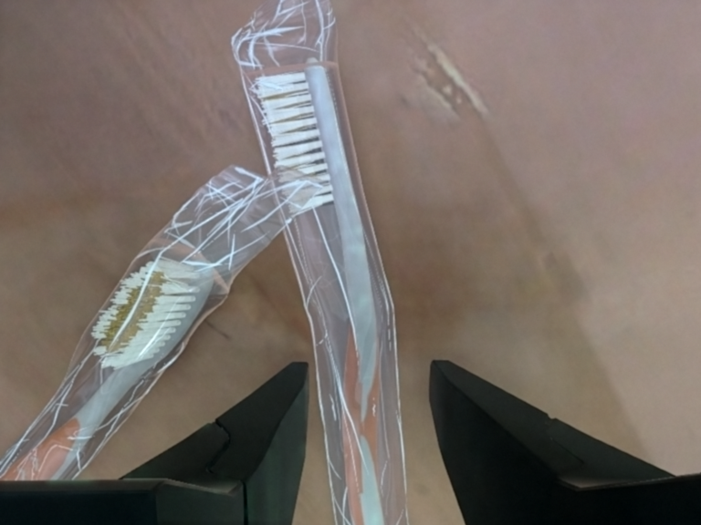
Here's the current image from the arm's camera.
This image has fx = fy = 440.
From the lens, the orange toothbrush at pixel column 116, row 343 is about 9.4 centimeters away.
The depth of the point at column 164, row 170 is 10.7 centimeters.
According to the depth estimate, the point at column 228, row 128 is 10.5 centimeters from the camera.
